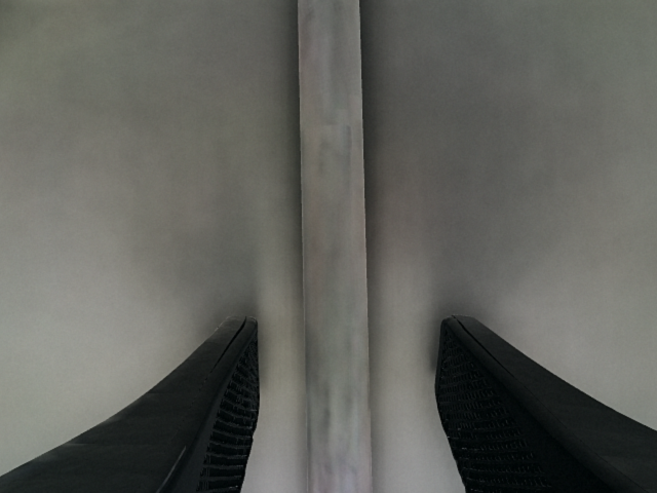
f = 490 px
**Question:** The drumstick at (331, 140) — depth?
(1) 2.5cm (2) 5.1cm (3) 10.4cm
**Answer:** 3

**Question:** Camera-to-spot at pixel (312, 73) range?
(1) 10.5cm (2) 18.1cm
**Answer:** 1

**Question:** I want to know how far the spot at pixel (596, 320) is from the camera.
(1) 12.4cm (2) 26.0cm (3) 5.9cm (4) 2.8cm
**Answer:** 1

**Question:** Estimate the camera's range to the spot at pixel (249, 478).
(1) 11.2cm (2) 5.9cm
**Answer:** 1

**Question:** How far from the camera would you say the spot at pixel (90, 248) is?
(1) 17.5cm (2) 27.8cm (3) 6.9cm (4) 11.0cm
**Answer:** 4

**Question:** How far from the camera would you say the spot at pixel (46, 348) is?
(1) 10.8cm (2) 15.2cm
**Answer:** 1

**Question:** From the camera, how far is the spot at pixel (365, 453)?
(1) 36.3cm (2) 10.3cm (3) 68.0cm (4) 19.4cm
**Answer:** 2

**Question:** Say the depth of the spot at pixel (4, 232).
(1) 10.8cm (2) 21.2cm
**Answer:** 1

